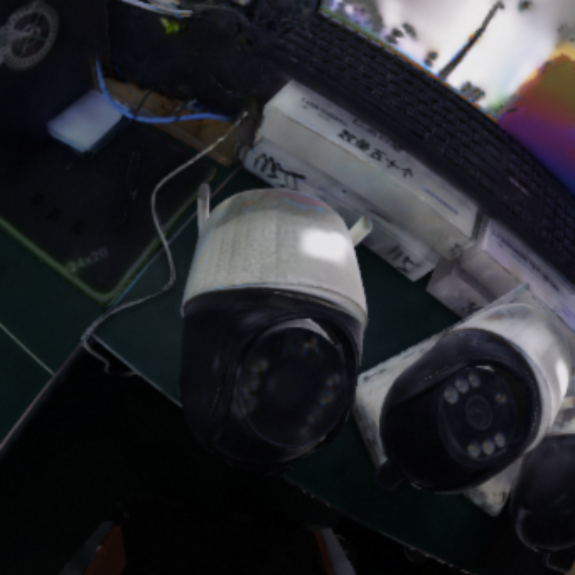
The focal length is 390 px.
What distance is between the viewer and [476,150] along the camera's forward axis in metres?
0.380

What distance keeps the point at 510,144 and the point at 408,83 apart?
152 millimetres

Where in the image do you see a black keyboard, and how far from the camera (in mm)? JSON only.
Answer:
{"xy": [353, 85], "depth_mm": 364}

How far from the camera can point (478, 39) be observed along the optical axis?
337 mm

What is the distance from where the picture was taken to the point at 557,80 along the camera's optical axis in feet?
1.040

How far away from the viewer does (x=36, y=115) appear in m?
0.329

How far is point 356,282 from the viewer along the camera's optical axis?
209mm

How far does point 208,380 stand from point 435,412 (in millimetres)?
132

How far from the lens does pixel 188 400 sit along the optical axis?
0.626 feet

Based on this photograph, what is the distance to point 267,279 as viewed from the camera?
0.608 ft

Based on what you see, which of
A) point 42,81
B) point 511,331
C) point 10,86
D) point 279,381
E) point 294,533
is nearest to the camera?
point 279,381

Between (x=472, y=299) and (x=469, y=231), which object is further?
(x=472, y=299)

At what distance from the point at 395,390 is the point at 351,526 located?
916 mm

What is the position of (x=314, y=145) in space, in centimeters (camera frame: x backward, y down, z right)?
(-36.4, -13.8, 2.8)

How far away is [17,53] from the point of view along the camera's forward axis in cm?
24.8

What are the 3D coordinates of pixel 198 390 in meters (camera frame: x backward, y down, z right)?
(-0.185, 0.051, -0.043)

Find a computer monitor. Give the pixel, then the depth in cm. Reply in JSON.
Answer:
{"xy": [562, 44], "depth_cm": 28.1}

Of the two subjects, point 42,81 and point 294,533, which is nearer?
point 42,81

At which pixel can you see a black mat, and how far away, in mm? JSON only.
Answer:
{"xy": [86, 189], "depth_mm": 359}

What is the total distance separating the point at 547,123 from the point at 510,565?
530 millimetres
